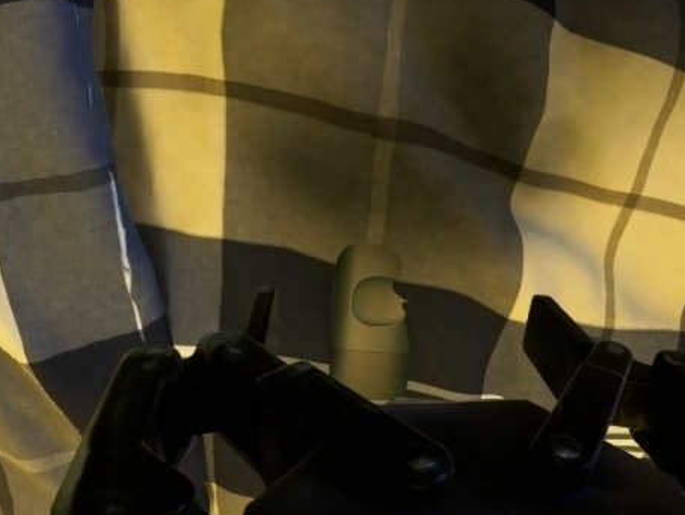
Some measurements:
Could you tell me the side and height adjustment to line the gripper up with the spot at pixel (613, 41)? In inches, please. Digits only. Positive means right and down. 4.5, -4.4
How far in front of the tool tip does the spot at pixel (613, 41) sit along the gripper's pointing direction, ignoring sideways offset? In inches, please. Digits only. 2.5
